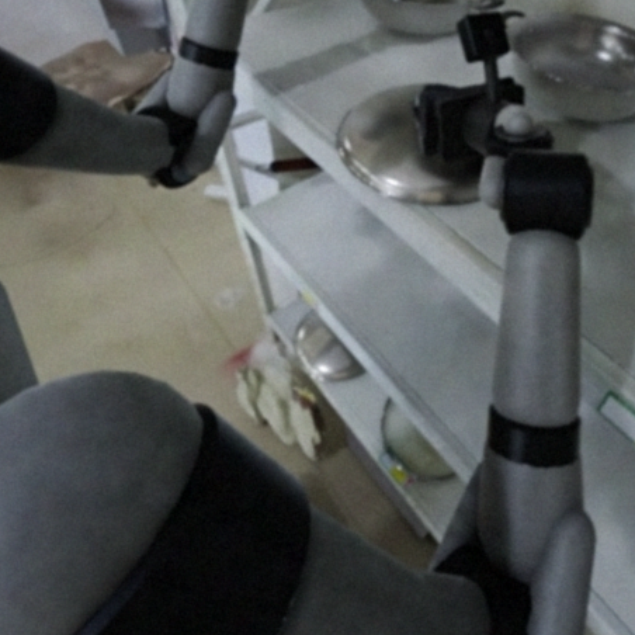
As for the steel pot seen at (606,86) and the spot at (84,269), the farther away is the spot at (84,269).
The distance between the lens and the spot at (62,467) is 18.4 centimeters.
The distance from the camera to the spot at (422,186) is 48.1 centimeters.
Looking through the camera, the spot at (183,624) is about 19.9 centimeters away.
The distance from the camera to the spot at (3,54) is 38.9 centimeters.
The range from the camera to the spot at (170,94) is 58.7 centimeters.
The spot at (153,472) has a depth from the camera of 19.4 centimeters.
